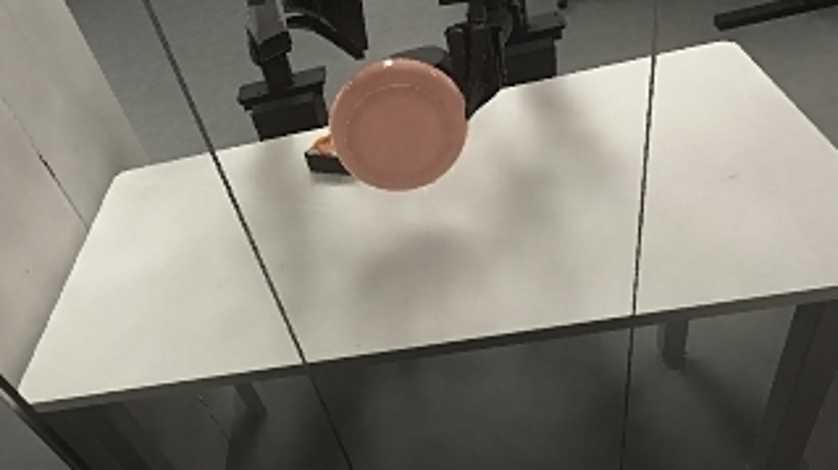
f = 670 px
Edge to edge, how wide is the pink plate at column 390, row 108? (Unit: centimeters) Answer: Something like 19.0 cm.
